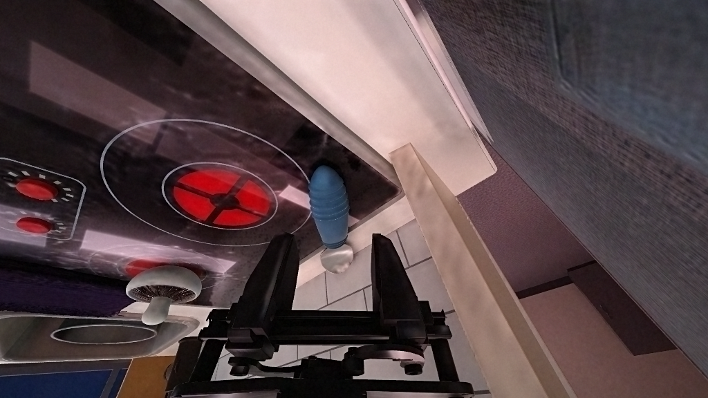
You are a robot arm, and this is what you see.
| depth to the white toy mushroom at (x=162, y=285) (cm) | 15.9 |
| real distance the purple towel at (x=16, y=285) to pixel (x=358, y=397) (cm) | 25.1 |
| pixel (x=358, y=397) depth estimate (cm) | 6.7 |
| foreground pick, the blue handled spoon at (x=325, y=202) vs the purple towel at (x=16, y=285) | blue handled spoon |
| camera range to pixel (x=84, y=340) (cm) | 34.7 |
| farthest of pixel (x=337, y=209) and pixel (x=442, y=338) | pixel (x=337, y=209) |
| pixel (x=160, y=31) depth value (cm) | 7.2 |
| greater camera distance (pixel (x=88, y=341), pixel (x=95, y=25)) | pixel (x=88, y=341) |
